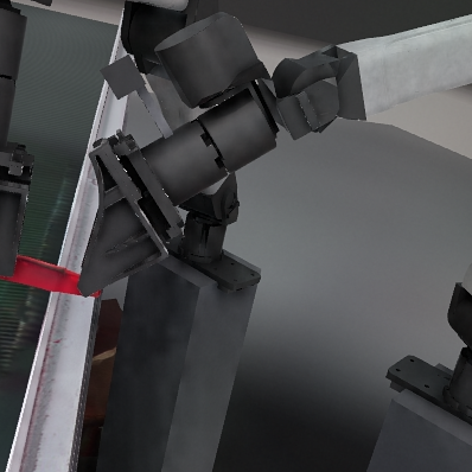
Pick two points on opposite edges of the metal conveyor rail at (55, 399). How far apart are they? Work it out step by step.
Actual span ≈ 3.8 cm
Endpoints: (35, 395), (79, 404)
Span in pixels = √((79 − 35)² + (404 − 395)²) = 45 px
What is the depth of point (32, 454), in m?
0.513
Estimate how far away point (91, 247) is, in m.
0.524
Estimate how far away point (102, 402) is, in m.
1.333
